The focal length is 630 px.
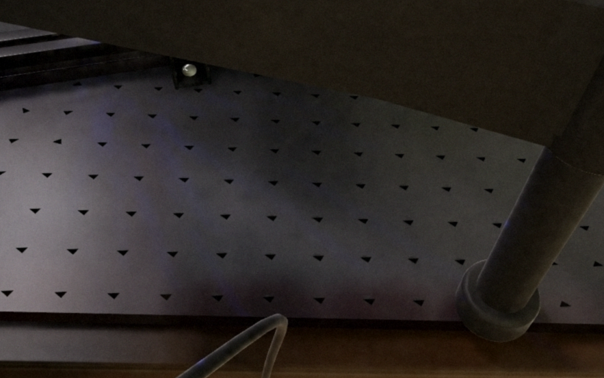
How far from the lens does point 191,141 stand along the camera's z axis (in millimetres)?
446

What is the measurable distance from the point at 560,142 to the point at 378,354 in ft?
0.566

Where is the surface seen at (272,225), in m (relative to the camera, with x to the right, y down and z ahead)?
(-0.019, 0.024, 0.403)

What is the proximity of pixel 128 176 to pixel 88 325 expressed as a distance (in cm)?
10.6

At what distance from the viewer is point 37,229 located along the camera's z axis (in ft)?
1.283

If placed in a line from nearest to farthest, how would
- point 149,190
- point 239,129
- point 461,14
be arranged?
point 461,14, point 149,190, point 239,129

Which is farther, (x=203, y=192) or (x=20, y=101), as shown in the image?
(x=20, y=101)

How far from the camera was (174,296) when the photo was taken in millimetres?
366

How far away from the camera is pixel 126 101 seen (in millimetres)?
468

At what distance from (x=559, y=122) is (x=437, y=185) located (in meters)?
0.193

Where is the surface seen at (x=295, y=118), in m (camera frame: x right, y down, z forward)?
(-0.005, -0.053, 0.467)

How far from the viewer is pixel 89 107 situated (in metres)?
0.463

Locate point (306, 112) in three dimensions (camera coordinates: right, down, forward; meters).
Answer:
(0.004, -0.057, 0.472)

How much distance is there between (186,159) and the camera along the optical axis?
0.435m

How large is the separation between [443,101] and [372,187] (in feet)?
0.605

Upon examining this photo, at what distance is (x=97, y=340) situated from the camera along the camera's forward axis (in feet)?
1.175

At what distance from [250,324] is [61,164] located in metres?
0.173

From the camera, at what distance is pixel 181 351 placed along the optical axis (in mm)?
356

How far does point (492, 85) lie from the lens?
0.236 m

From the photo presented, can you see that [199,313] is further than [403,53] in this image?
Yes

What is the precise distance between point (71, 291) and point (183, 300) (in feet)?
0.213

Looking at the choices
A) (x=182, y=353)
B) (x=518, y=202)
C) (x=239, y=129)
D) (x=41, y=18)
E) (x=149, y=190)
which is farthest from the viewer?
(x=239, y=129)

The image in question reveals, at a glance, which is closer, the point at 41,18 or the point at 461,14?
the point at 461,14
